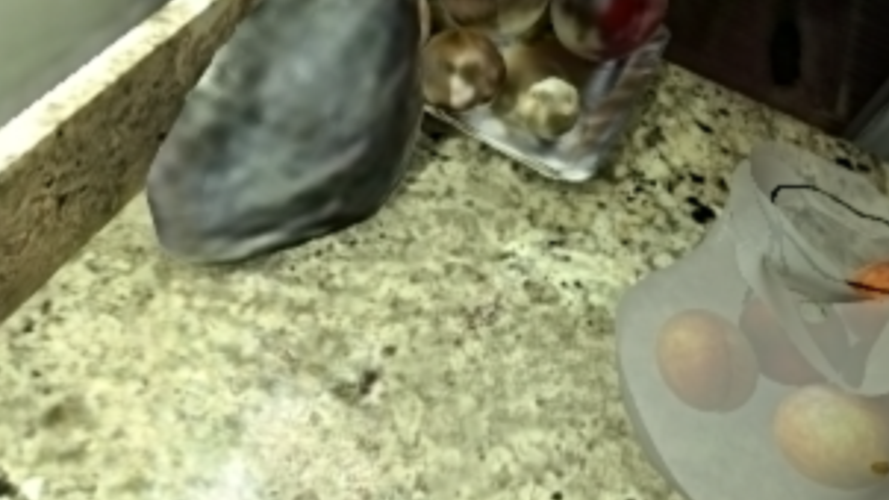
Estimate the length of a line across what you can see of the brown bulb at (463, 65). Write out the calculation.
Actual size ~ 6.4 cm
Edges: (461, 29), (467, 114)
Apparent size = sqrt((467 - 461)**2 + (114 - 29)**2) = 85 px
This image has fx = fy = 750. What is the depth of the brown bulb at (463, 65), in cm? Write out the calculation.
Distance from the camera = focal length * actual size / apparent size = 750 * 6.4 / 85 = 56.5 cm
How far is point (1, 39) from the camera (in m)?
0.372
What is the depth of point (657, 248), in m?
0.577
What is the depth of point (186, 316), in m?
0.468
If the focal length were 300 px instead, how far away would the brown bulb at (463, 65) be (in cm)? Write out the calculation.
Distance from the camera = focal length * actual size / apparent size = 300 * 6.4 / 85 = 22.6 cm
